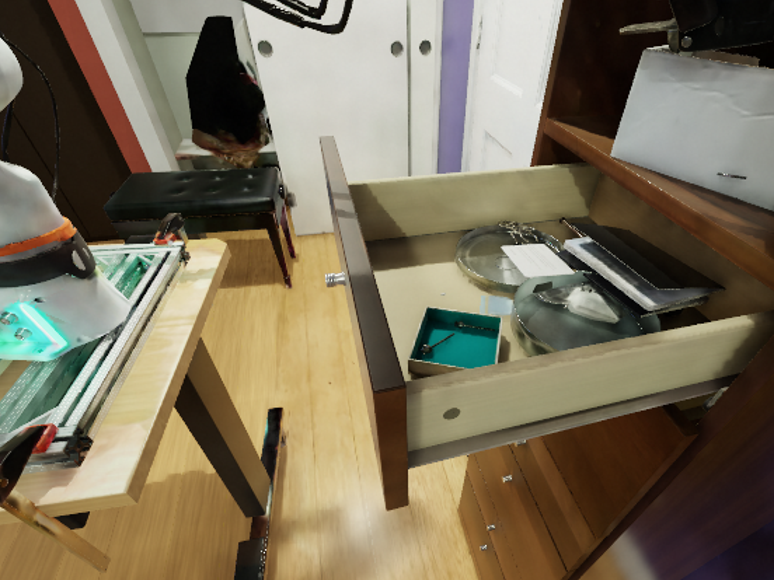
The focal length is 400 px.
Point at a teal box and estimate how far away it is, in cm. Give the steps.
Pixel: (483, 345)
Endpoints: (415, 340), (498, 351)
Size in pixels = sqrt((498 - 415)**2 + (351 - 340)**2) = 84 px
Real size ~ 7.4 cm
Depth = focal length * real size / size in pixels = 400 * 7.4 / 84 = 35.2 cm
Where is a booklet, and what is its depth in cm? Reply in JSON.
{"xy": [665, 282], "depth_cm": 33.9}
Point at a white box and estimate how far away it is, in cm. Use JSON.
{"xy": [729, 94], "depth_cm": 28.8}
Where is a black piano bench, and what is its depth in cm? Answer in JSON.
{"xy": [167, 191], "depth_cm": 167.1}
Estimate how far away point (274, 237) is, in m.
1.790
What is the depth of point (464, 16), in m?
1.589
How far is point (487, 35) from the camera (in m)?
1.438
